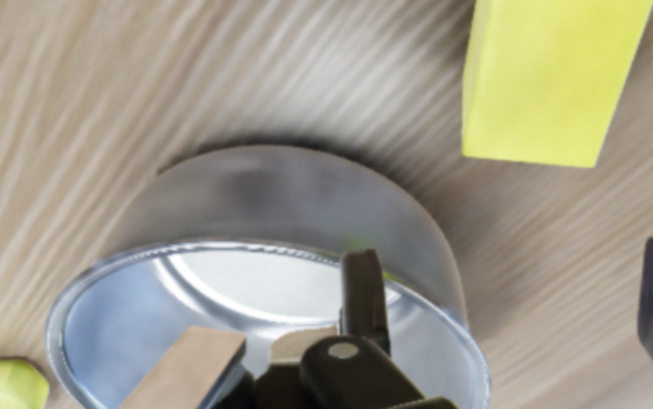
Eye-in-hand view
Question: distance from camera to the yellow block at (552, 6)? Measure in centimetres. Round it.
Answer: The depth is 17 cm.

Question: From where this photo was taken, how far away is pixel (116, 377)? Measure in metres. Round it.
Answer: Around 0.26 m.

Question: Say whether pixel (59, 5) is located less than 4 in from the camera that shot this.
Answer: no

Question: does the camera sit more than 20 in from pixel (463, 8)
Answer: no

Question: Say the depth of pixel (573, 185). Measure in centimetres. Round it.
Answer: Maybe 24 cm.

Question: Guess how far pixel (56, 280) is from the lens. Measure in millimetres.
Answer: Depth: 297 mm.

